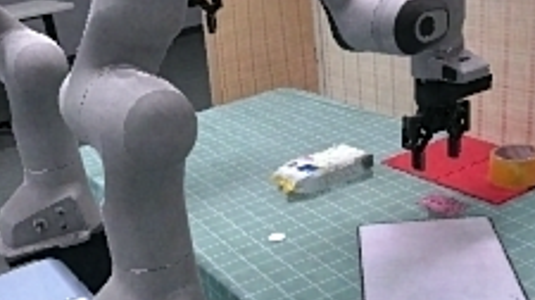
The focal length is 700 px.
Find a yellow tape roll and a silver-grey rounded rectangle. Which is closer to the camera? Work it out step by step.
Yellow tape roll: at (510, 170), depth ≈ 129.1 cm
Silver-grey rounded rectangle: at (483, 277), depth ≈ 104.5 cm
Comparison: 104.5 < 129.1
Answer: silver-grey rounded rectangle
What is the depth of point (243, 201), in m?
1.43
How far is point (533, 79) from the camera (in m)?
1.40
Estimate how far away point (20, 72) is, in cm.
116.5
